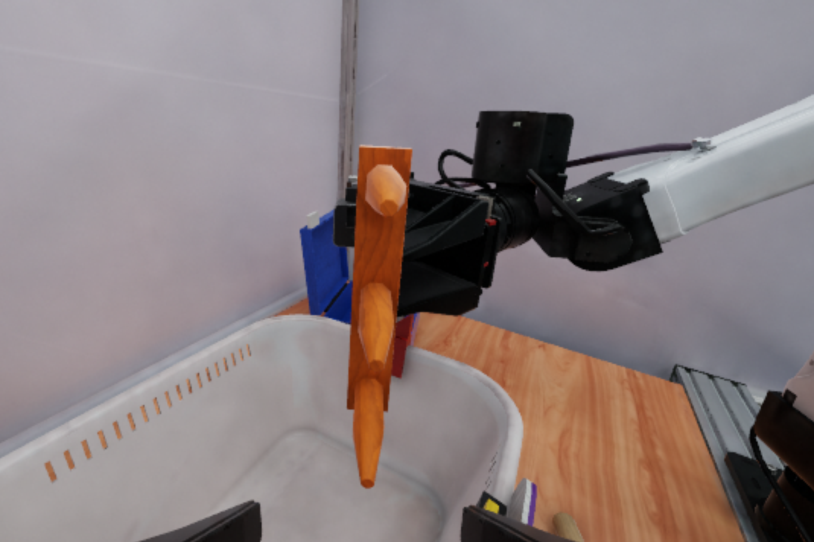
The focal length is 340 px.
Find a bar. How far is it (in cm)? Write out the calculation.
Pixel: (372, 311)
Opposite edges: (359, 472), (386, 146)
Span in pixels = √((386 - 359)² + (472 - 146)²) = 327 px
Real span ≈ 13.3 cm
Depth = focal length × real span / span in pixels = 340 × 13.3 / 327 = 13.8 cm
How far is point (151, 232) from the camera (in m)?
0.520
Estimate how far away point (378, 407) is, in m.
0.161
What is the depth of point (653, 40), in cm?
54.4
